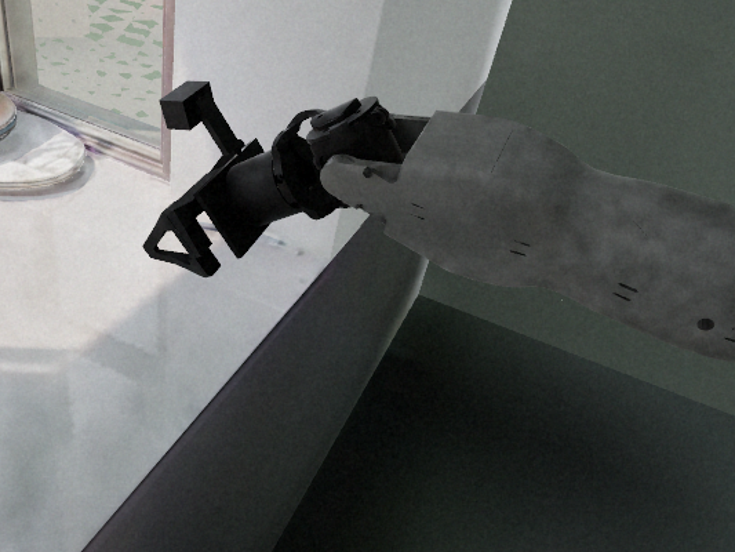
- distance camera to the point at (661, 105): 6 ft
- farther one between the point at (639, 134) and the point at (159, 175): the point at (639, 134)
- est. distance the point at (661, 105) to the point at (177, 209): 5 ft
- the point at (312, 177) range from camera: 2 ft
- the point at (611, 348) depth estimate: 7 ft
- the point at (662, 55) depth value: 5 ft
